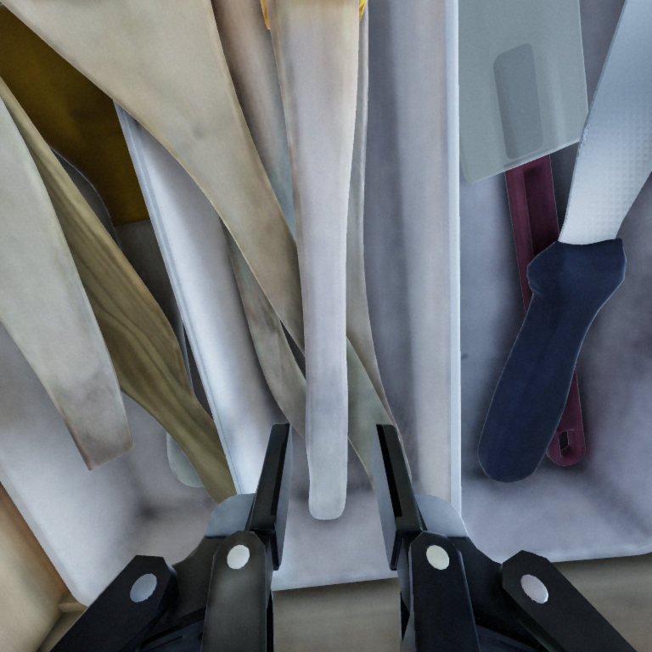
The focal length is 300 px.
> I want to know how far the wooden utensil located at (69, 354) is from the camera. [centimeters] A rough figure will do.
10
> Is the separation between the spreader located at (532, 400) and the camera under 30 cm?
yep
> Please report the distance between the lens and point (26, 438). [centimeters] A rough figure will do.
13
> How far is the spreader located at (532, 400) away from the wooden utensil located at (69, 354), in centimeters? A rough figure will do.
18
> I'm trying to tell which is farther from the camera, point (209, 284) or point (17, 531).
point (17, 531)
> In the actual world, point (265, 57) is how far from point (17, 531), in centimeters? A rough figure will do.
23
